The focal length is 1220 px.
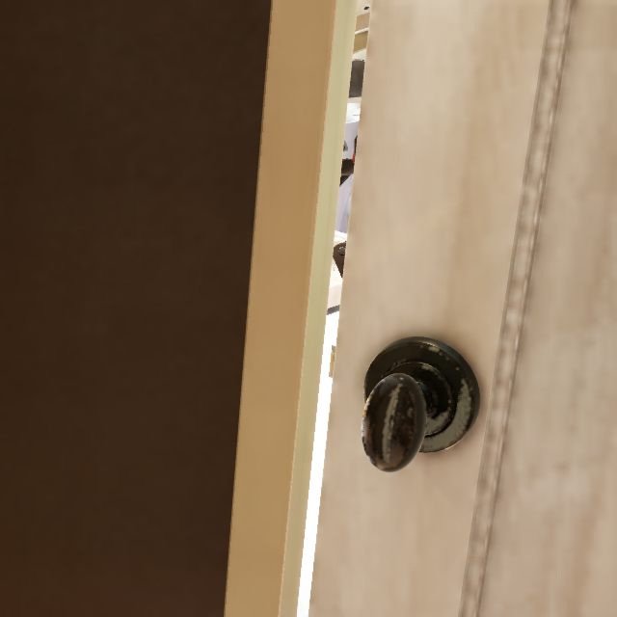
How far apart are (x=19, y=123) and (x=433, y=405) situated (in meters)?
0.41

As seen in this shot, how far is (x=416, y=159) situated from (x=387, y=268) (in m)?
0.07

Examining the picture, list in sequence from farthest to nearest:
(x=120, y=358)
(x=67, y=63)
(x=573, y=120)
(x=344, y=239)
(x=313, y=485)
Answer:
(x=313, y=485) → (x=344, y=239) → (x=573, y=120) → (x=120, y=358) → (x=67, y=63)

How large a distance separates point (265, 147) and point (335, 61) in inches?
2.26

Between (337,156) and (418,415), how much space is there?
286 mm

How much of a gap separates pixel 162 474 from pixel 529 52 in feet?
1.19

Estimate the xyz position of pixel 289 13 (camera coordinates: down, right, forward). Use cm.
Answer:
(-7.9, -0.5, 32.7)

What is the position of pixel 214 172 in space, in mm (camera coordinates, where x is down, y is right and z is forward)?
(-38, -26, 341)

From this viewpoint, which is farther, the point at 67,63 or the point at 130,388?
the point at 130,388

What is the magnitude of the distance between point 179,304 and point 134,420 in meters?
0.04

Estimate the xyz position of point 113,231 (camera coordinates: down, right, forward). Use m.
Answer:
(-0.022, -0.055, 0.346)

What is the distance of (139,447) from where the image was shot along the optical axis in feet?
1.21

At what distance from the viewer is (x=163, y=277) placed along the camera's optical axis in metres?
0.35

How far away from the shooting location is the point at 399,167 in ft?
2.24

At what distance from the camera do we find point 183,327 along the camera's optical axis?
0.36 meters

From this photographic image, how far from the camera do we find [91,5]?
0.33 metres

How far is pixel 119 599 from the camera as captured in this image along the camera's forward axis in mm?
384

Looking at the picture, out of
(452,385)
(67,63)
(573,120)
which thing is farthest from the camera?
(452,385)

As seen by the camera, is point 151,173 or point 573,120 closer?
point 151,173

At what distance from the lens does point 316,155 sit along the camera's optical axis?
0.34 m

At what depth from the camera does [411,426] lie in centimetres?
65.1

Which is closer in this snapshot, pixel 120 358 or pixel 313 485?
pixel 120 358

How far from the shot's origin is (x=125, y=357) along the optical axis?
0.36 meters
